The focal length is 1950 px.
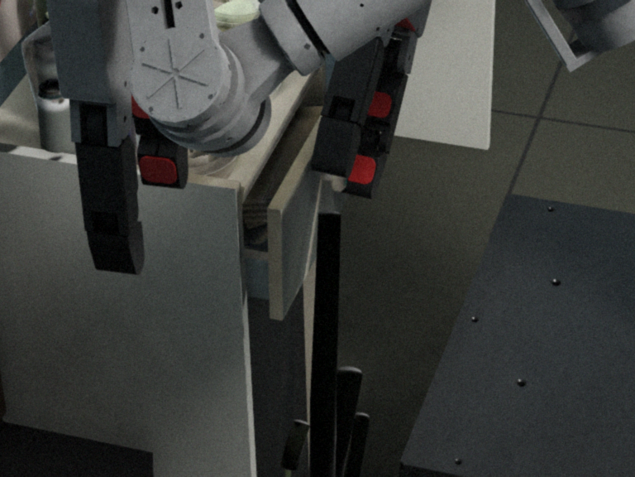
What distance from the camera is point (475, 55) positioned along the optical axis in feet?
10.430

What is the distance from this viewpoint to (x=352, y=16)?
4.782ft

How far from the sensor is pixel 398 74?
2128 mm

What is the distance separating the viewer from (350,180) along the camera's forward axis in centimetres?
211.6

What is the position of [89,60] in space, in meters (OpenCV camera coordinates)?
(-0.183, -0.143, 1.565)

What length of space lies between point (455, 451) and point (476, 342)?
184 mm

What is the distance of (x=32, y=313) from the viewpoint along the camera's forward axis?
6.955 feet

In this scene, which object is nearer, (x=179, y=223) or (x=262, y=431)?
(x=179, y=223)

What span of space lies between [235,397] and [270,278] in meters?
0.168

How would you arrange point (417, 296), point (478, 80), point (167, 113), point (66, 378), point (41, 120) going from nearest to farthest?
point (167, 113) → point (41, 120) → point (66, 378) → point (417, 296) → point (478, 80)

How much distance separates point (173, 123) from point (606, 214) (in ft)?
3.610

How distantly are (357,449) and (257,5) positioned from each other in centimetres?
47.4

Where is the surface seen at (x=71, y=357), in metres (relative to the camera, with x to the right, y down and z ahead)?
(-0.270, 0.130, 2.142)

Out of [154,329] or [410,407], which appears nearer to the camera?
[154,329]

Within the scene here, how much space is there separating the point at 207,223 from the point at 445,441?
0.372 meters

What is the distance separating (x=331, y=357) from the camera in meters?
1.908

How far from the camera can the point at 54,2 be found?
5.049 feet

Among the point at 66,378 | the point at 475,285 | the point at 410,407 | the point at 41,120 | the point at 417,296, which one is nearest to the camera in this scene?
the point at 41,120

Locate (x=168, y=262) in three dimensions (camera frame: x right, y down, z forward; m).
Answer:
(-0.154, 0.024, 2.017)

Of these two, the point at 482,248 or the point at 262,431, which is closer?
the point at 262,431

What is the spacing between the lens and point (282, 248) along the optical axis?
1.980 m

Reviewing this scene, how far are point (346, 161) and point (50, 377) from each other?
44.1 centimetres

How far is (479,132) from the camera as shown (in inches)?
128.59
